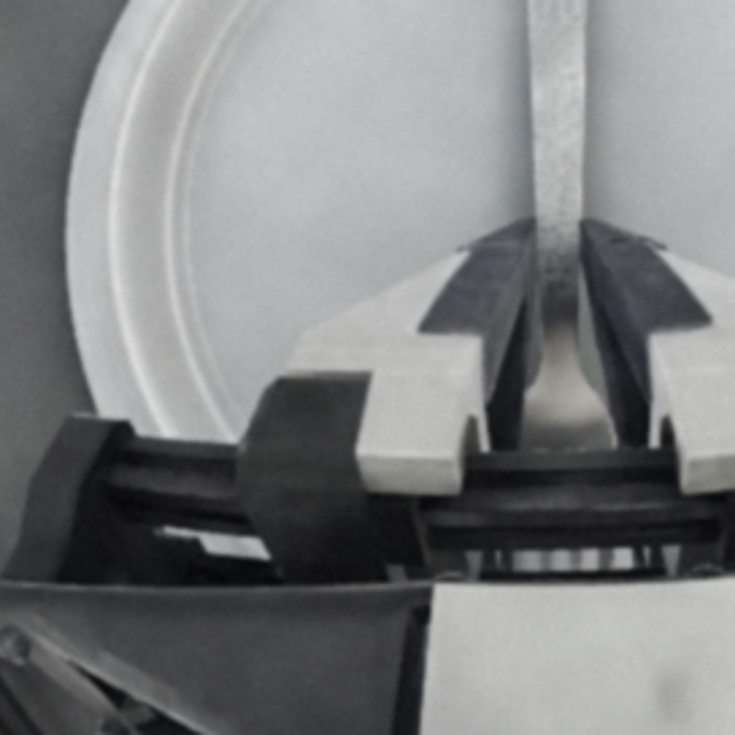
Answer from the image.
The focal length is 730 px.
From the lens, the spot at pixel [509, 268] is about 5 inches away.
Relative to the camera, the spot at pixel [687, 71] sits at a depth of 6 inches.
The spot at pixel [603, 514] has a depth from the camera of 3 inches.
The estimated distance from the spot at pixel [603, 514] to the spot at pixel [687, 71] is 5 inches.
Between the spot at pixel [655, 474] and the spot at pixel [590, 158], the object deeper in the scene is the spot at pixel [590, 158].
